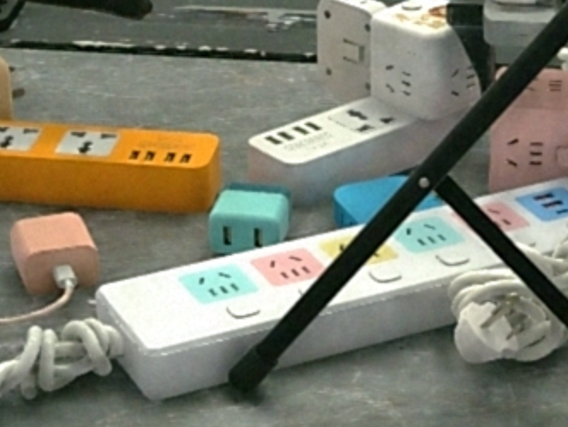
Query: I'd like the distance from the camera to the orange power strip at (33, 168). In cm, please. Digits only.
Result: 121.4
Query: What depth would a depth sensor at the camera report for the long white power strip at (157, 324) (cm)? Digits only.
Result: 103.0
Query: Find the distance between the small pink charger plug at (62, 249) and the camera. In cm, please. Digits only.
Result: 111.4
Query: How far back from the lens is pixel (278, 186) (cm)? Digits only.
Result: 118.1
